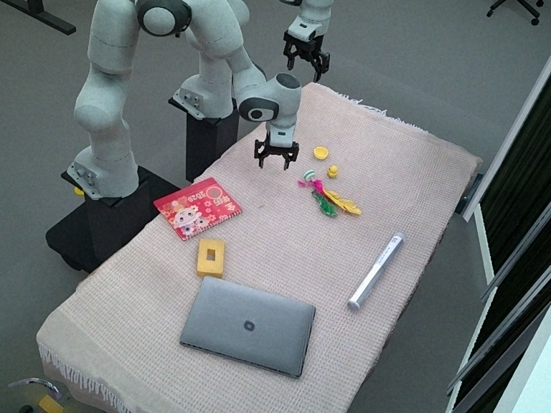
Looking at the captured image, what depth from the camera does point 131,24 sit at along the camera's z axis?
1.259 m

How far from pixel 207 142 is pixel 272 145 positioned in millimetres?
535

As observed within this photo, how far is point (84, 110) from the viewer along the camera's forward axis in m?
1.345

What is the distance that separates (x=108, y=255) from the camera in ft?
6.155

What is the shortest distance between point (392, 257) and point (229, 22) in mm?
806

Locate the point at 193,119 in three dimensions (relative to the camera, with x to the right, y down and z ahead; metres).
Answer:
(-0.299, -0.317, 1.998)

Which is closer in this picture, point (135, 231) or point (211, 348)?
point (211, 348)

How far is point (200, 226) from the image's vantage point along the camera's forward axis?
5.310 ft

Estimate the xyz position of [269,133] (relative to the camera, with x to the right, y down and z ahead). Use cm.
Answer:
(-1.7, -21.1, 157.3)

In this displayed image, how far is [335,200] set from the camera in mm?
1744

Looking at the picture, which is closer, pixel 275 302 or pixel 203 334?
pixel 203 334

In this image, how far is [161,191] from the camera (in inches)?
96.72

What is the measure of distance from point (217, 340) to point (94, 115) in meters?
0.636

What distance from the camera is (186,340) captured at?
1.360m

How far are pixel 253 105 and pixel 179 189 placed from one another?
1085mm

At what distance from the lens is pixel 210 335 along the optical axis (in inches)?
54.22

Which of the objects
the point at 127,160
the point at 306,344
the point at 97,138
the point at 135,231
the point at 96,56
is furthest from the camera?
the point at 135,231
